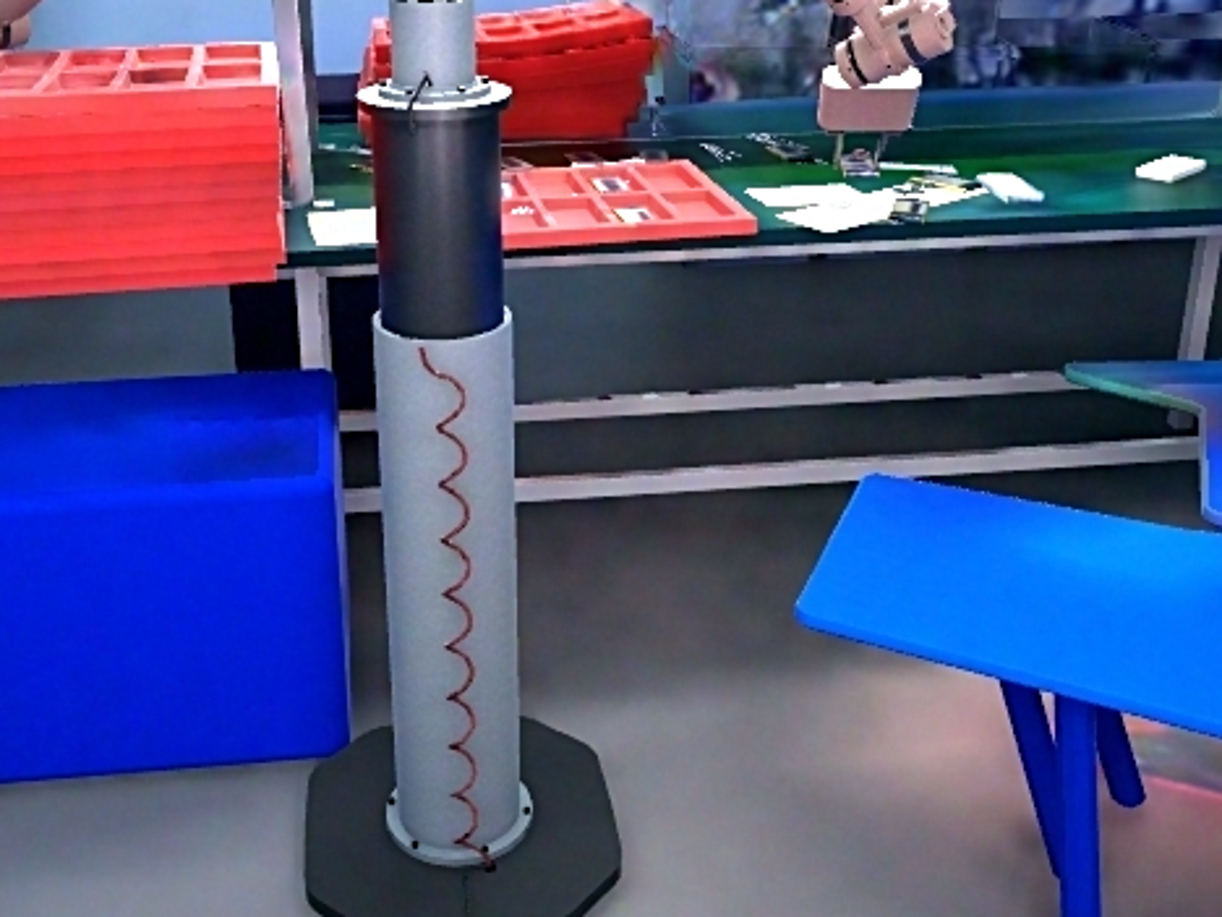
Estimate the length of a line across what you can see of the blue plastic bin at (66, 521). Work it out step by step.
Actual size ≈ 63.5 cm
Opposite edges: (66, 381), (90, 775)
Apparent size = √((90 - 66)² + (775 - 381)²) = 395 px
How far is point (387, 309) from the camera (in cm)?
174.6
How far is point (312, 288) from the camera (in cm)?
252.5
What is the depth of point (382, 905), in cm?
189.5
